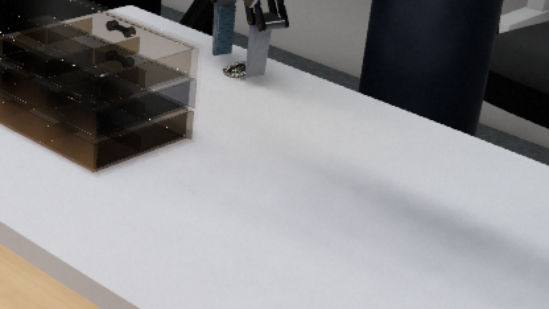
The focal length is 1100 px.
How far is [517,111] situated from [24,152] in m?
0.980

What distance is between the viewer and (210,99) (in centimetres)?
120.1

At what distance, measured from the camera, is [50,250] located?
87.7cm

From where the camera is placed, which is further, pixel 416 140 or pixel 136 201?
pixel 416 140

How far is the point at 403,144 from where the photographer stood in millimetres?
1146

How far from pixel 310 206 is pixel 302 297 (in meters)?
0.154

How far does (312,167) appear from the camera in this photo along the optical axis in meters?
1.073

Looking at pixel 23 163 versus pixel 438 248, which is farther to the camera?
pixel 23 163

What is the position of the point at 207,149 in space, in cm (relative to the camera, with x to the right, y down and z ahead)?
(-6.6, -0.5, 108.3)

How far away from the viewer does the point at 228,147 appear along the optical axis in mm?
1094

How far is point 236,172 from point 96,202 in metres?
0.149

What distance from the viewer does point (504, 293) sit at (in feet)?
2.943

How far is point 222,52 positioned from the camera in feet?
4.253

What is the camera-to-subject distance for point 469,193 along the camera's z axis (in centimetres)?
105.8

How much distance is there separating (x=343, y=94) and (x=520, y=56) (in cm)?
73.0

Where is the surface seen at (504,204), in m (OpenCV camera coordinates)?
(0.216, 0.047, 1.046)
